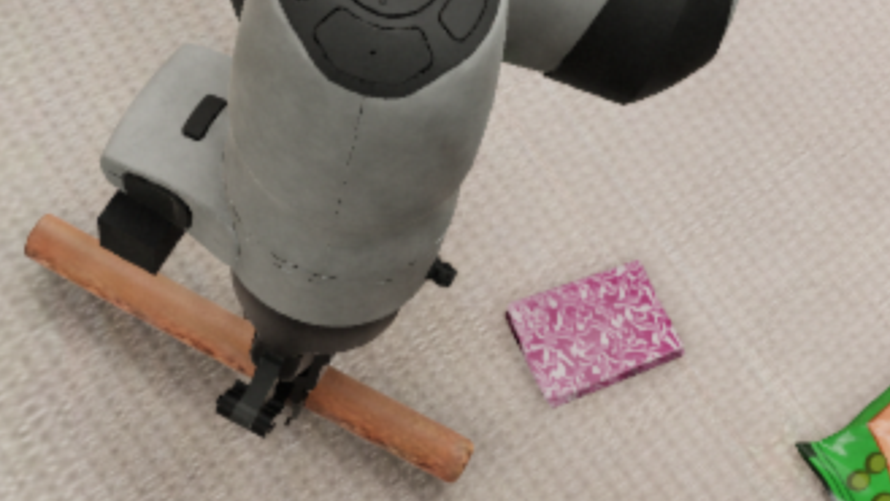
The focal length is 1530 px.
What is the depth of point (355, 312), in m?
0.593
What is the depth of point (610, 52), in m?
0.551
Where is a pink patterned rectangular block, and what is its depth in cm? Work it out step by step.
Location: (566, 342)
Endpoints: (576, 280), (614, 376)
Apparent size = √((614 - 576)² + (376 - 280)²) = 103 px
True size ≈ 5.8 cm
Depth = focal length · true size / apparent size = 1530 · 5.8 / 103 = 86.2 cm
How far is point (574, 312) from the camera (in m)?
0.847
